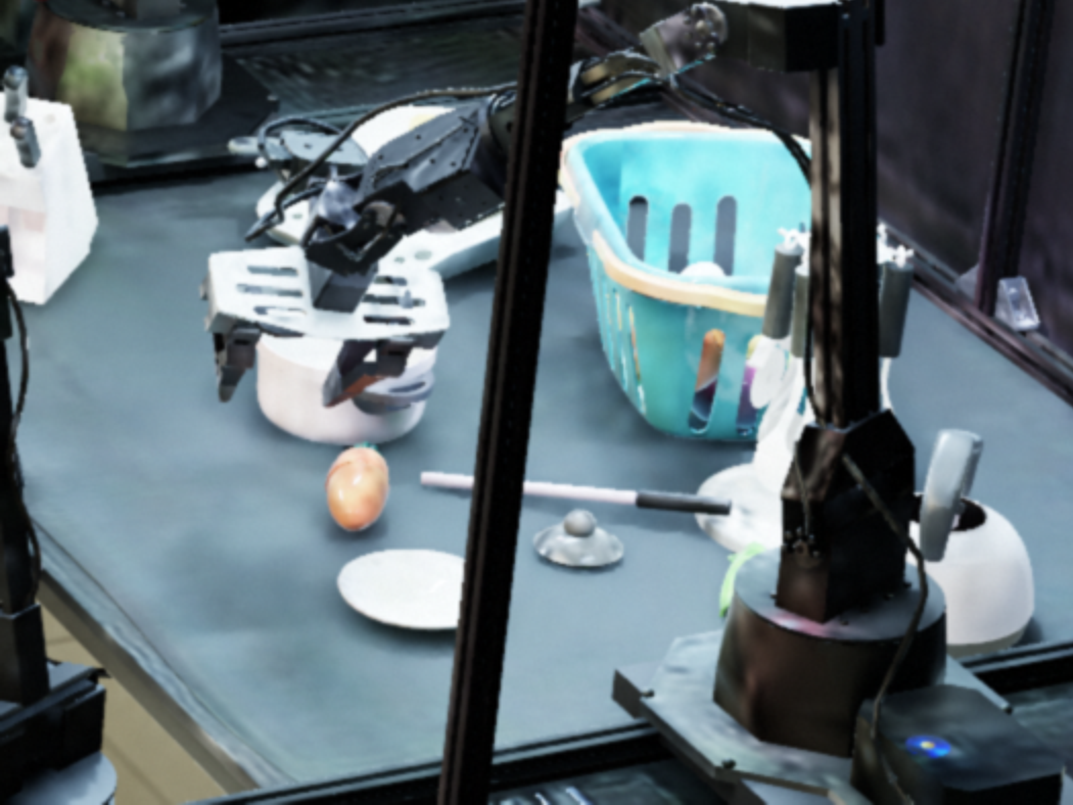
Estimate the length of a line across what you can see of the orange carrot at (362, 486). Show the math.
Physical span ≈ 3.8 cm
Edges: (325, 486), (387, 486)
Span in the image = 387 - 325 = 62 px
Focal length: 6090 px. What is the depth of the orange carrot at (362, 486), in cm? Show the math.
Depth = focal length × physical span / span in the image = 6090 × 3.8 / 62 = 373.3 cm
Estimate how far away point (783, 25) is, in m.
3.37
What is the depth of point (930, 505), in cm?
367.2
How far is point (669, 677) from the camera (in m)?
3.56
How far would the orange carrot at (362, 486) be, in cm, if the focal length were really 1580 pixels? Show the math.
Depth = focal length × physical span / span in the image = 1580 × 3.8 / 62 = 96.8 cm
